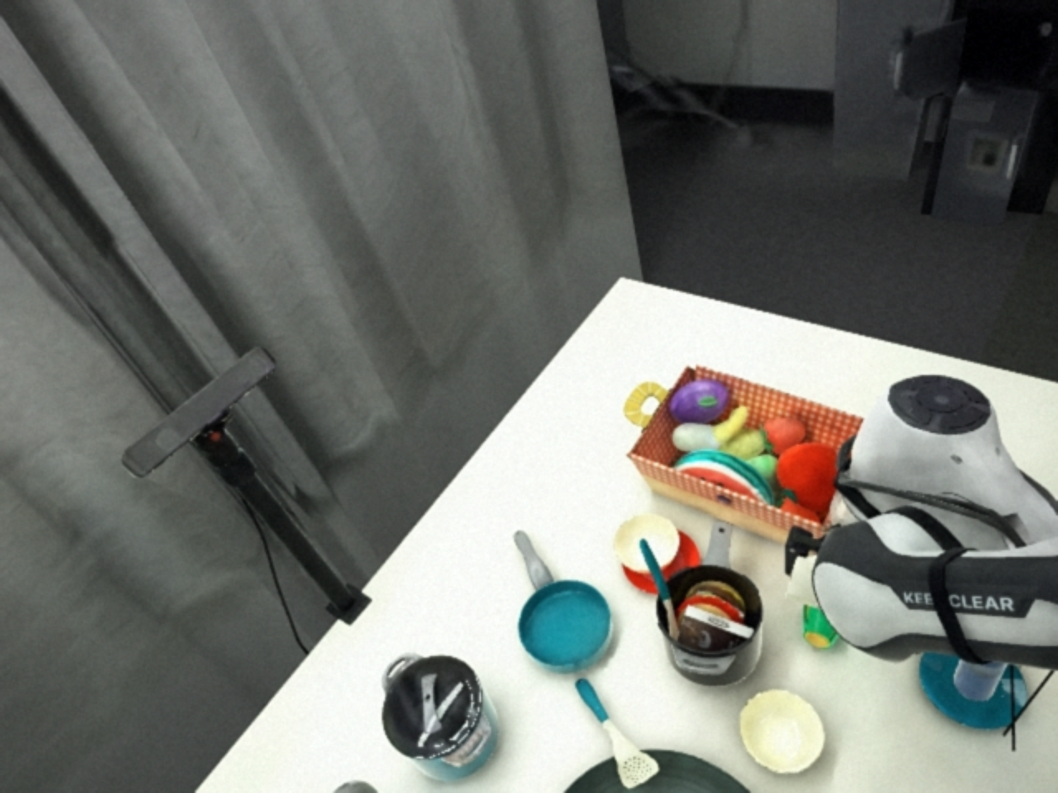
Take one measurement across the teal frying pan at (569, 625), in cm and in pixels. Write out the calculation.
Actual span ≈ 10.0 cm
Opposite edges: (524, 603), (604, 599)
Apparent span = √((604 − 524)² + (603 − 599)²) = 80 px
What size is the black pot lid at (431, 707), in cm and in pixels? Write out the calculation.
Actual span ≈ 11.1 cm
Opposite edges: (393, 746), (470, 669)
Apparent span = √((470 − 393)² + (746 − 669)²) = 109 px
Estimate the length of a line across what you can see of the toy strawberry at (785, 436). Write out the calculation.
Actual span ≈ 5.1 cm
Opposite edges: (762, 436), (803, 436)
Apparent span = 803 − 762 = 41 px
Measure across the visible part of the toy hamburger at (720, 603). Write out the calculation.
Actual span ≈ 7.0 cm
Opposite edges: (681, 606), (743, 602)
Apparent span = √((743 − 681)² + (606 − 602)²) = 62 px
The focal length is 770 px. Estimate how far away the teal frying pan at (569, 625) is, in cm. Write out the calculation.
Depth = focal length × actual span ÷ apparent span = 770 × 10.0 ÷ 80 = 96.2 cm
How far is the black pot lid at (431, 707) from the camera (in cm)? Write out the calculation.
Depth = focal length × actual span ÷ apparent span = 770 × 11.1 ÷ 109 = 78.4 cm
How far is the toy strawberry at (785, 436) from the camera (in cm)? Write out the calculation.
Depth = focal length × actual span ÷ apparent span = 770 × 5.1 ÷ 41 = 95.8 cm
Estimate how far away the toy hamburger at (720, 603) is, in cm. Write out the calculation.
Depth = focal length × actual span ÷ apparent span = 770 × 7.0 ÷ 62 = 86.9 cm
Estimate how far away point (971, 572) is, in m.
0.436
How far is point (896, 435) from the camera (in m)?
0.571
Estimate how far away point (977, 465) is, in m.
0.545
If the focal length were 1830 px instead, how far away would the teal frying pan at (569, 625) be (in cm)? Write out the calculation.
Depth = focal length × actual span ÷ apparent span = 1830 × 10.0 ÷ 80 = 228.8 cm
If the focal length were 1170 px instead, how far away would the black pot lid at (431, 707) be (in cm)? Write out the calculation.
Depth = focal length × actual span ÷ apparent span = 1170 × 11.1 ÷ 109 = 119.1 cm
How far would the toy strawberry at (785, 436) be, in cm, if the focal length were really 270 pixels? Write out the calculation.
Depth = focal length × actual span ÷ apparent span = 270 × 5.1 ÷ 41 = 33.6 cm
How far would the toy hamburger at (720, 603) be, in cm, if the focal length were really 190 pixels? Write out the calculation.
Depth = focal length × actual span ÷ apparent span = 190 × 7.0 ÷ 62 = 21.5 cm
